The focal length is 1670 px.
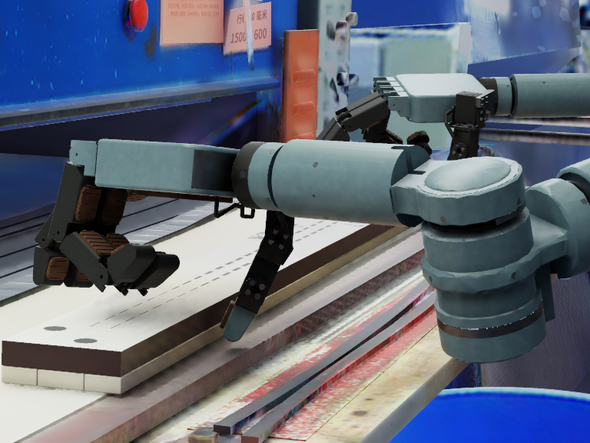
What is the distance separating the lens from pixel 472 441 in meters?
2.634

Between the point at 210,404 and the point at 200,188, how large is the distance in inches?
5.56

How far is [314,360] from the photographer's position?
1178mm

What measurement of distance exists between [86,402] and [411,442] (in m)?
1.654

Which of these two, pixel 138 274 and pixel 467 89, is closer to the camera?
pixel 138 274

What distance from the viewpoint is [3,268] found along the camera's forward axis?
1.394 metres

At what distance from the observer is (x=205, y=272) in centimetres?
126.6

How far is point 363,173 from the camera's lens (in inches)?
37.96

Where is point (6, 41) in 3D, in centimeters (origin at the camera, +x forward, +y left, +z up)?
(154.0, 26.5, 16.5)

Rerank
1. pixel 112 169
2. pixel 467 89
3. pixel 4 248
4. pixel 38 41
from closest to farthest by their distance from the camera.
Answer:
1. pixel 112 169
2. pixel 4 248
3. pixel 38 41
4. pixel 467 89

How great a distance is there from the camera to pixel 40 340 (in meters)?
1.010

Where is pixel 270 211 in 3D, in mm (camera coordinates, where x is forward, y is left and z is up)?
(1110, 17, 6)

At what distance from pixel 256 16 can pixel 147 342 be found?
3.979 ft

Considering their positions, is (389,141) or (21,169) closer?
(389,141)

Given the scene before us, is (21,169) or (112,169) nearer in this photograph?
(112,169)

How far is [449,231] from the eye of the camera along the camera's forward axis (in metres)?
0.934

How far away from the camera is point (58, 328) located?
1.048 m

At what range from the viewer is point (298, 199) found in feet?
3.268

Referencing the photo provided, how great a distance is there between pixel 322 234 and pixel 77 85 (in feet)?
1.165

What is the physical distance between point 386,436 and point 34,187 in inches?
41.03

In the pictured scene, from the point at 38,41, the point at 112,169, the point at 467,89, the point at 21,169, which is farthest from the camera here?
the point at 21,169

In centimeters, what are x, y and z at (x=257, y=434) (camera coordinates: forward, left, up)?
(95.9, 2.1, -12.2)

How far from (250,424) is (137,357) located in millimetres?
80
